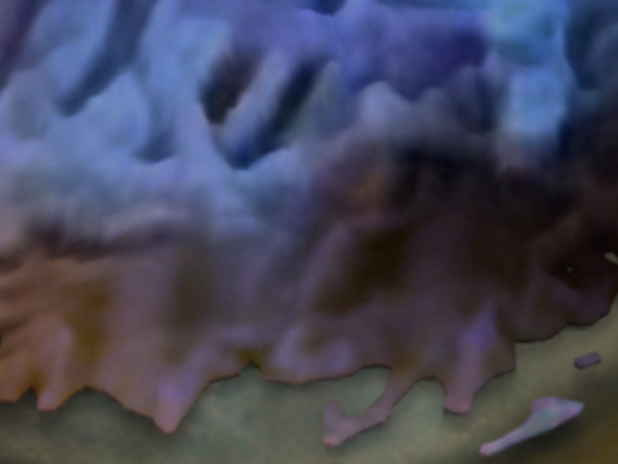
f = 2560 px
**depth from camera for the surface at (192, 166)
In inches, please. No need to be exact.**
The camera is 18 inches from the surface at (192, 166).

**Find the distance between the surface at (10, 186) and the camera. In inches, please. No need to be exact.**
Roughly 18 inches from the viewpoint.

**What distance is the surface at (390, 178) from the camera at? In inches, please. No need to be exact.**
Depth: 18 inches.

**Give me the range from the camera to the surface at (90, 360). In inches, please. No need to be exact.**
About 18 inches.

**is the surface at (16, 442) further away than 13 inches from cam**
Yes.

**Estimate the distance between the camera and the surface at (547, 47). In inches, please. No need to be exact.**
Looks like 18 inches.

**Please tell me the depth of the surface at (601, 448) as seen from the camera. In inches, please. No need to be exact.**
About 18 inches.

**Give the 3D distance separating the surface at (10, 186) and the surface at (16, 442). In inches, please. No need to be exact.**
2 inches

